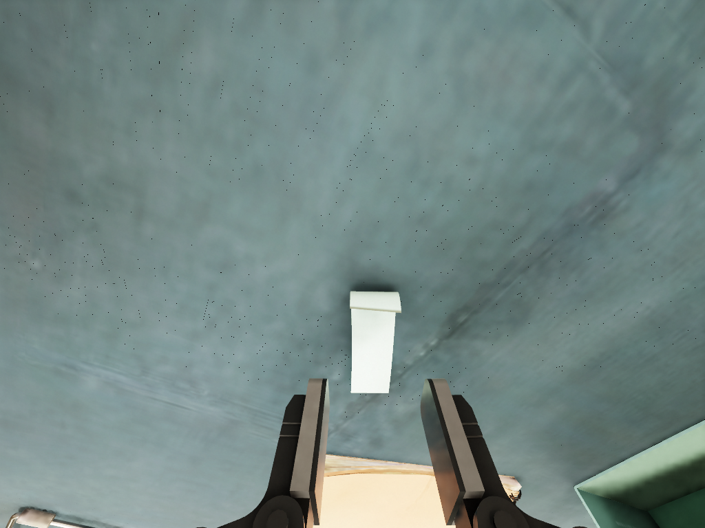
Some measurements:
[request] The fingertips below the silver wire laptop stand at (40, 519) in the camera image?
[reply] No.
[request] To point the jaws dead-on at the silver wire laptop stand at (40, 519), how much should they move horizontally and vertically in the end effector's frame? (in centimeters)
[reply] 24.5 cm to the left and 17.9 cm down.
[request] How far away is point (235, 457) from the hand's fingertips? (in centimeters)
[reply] 13.6 cm.
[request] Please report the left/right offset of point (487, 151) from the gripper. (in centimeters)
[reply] 3.4 cm to the right.
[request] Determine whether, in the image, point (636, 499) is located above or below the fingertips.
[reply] Below.
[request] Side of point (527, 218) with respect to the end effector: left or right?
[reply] Right.
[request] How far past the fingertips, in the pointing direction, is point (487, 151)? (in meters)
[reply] 0.032 m.
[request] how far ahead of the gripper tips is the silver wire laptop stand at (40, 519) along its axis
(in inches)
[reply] 1.0 in.
